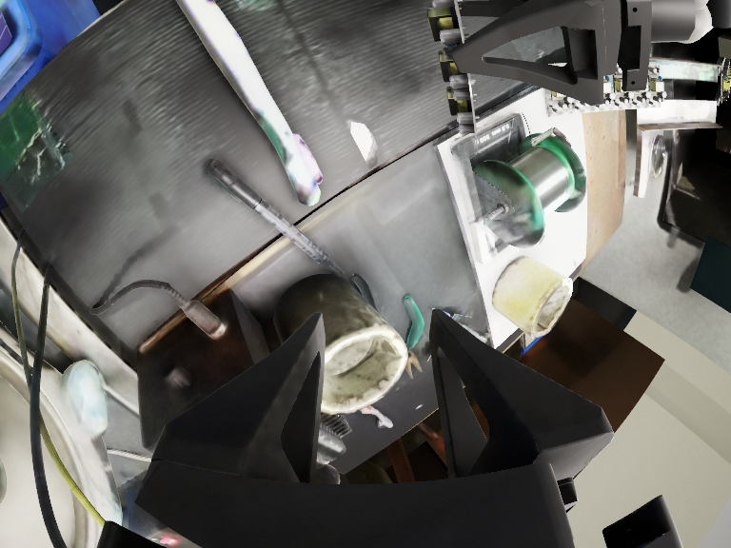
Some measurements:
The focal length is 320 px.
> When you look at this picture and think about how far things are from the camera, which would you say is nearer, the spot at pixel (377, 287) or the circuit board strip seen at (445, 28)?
The circuit board strip seen at (445, 28).
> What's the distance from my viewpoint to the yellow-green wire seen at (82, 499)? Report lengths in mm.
70 mm.
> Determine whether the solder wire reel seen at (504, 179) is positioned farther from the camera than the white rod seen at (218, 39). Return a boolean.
True
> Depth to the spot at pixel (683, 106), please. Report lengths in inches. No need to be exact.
10 in.
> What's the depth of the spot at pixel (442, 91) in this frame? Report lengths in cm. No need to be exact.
26 cm.
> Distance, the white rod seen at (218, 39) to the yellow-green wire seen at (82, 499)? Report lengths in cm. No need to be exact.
26 cm.
